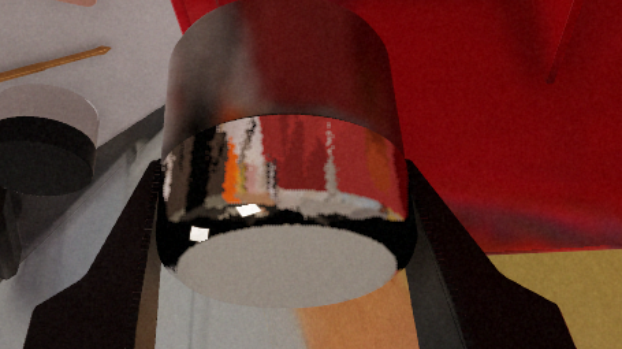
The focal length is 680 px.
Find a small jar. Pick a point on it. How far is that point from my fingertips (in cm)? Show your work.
Where the fingertips would meet: at (279, 166), depth: about 11.8 cm
Small jar: at (264, 36), depth: about 10.5 cm
Ahead = object depth - fingertip depth = 10.5 - 11.8 = -1.3 cm
Right of the fingertips: about -0.3 cm
Down from the fingertips: about -2.2 cm
Total distance = sqrt(ahead^2 + right^2 + down^2) = sqrt((-1.3)^2 + (-0.3)^2 + (-2.2)^2) = 2.6 cm
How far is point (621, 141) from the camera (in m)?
0.16
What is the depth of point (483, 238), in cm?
15.6
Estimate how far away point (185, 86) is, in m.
0.11
